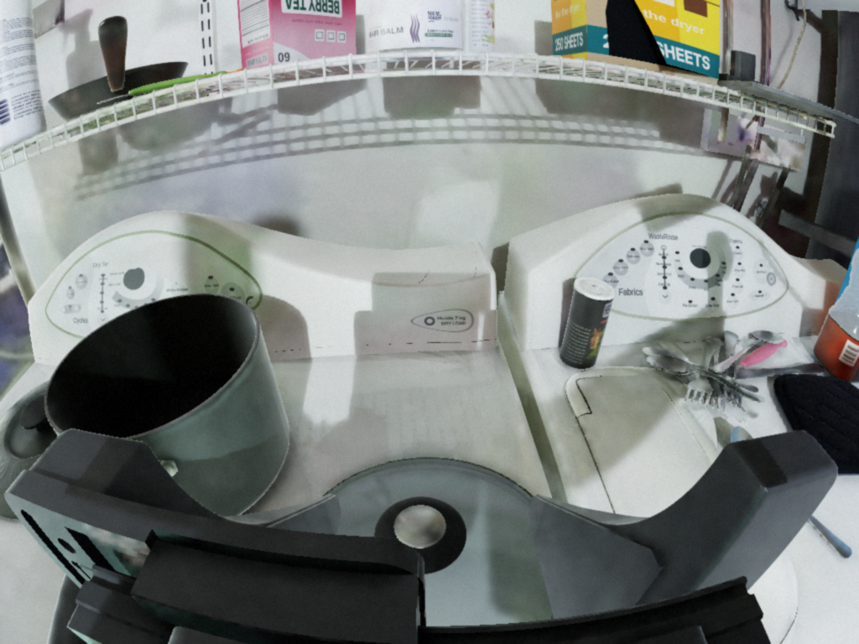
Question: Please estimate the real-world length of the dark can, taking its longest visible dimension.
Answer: 95 millimeters

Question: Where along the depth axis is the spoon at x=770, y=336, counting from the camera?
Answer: 448 millimeters

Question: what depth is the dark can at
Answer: 378 millimeters

